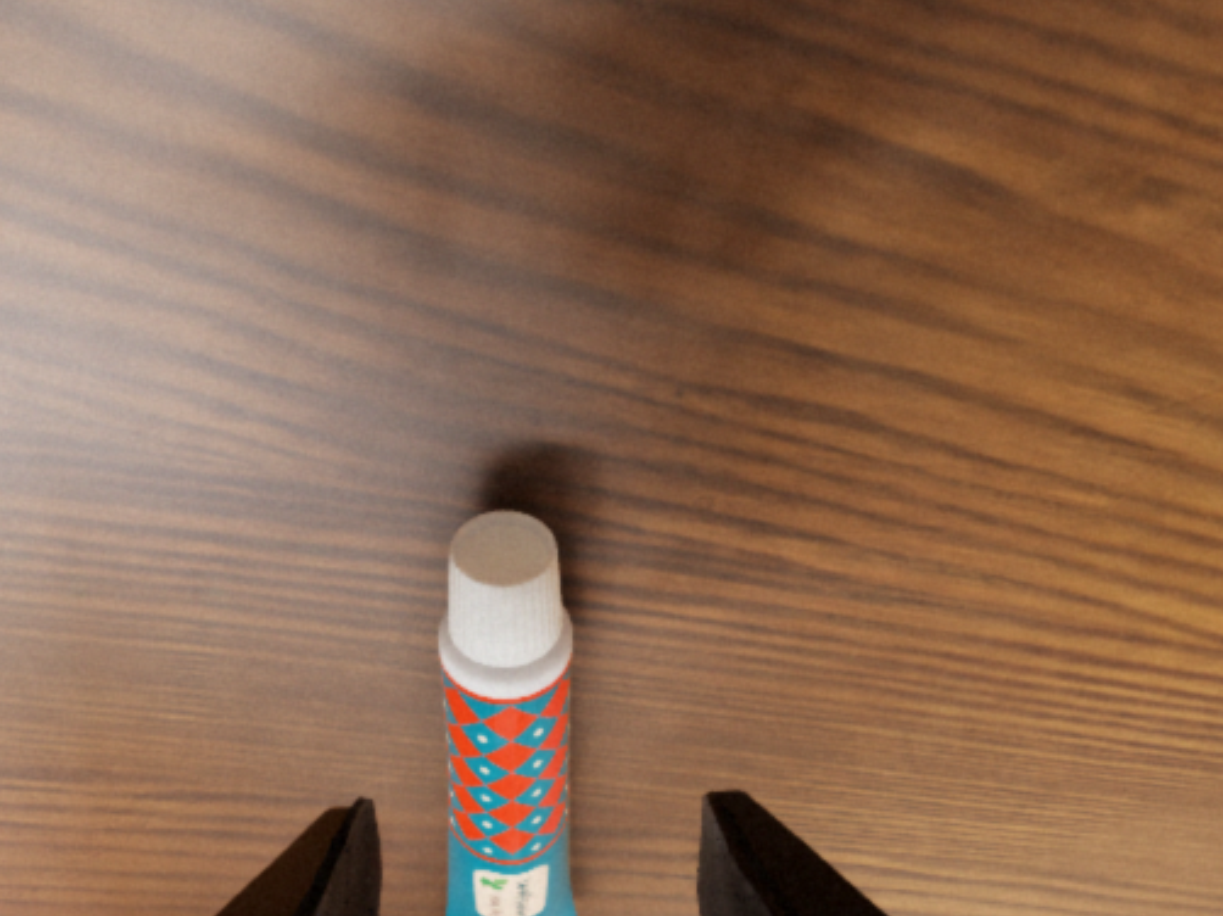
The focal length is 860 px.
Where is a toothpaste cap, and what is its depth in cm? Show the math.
Position in the image: (515, 559)
Edge pixels: (505, 512), (505, 667)
Apparent span = 667 - 512 = 155 px
Real span: about 2.3 cm
Depth = focal length * real span / apparent span = 860 * 2.3 / 155 = 12.8 cm
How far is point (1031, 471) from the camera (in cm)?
13.6
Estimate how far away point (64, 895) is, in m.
0.212
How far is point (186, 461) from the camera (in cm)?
12.7
